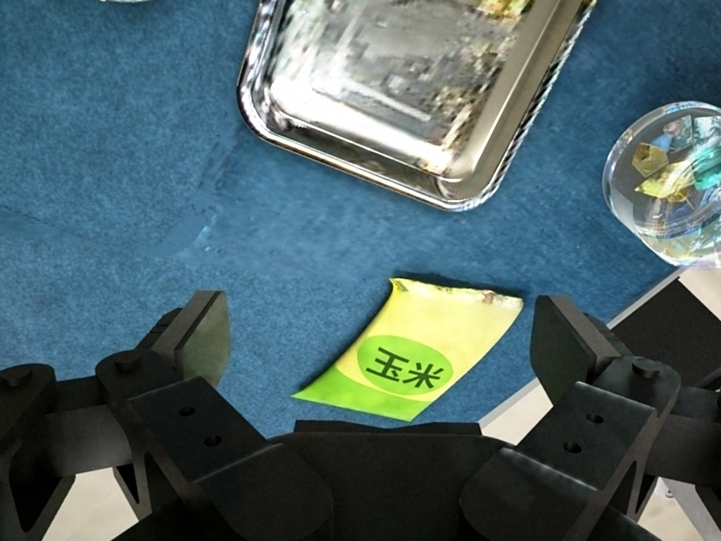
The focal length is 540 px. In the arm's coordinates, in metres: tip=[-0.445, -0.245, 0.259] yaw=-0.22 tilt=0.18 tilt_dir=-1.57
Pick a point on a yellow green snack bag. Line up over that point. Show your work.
Yellow green snack bag: pixel (412, 375)
Where the gripper would land: (360, 107)
Offset right in the image ≈ 0.045 m
Offset up in the image ≈ -0.216 m
Image right, in the arm's axes = (cos(yaw), sin(yaw)) = (cos(-0.22), sin(-0.22)) = (0.976, -0.218)
Image up, in the arm's axes = (-sin(yaw), cos(yaw)) = (0.218, 0.976)
Move = offset right × image right + offset up × image up = 0.045 × (0.976, -0.218) + (-0.216) × (0.218, 0.976) = (-0.003, -0.221) m
Target = tip + move = (-0.445, -0.245) + (-0.003, -0.221) = (-0.448, -0.466) m
Distance to move = √((-0.003)² + (-0.221)²) = 0.221 m
Lined up before the move (within 0.02 m)? 0.221 ≥ 0.02, so no
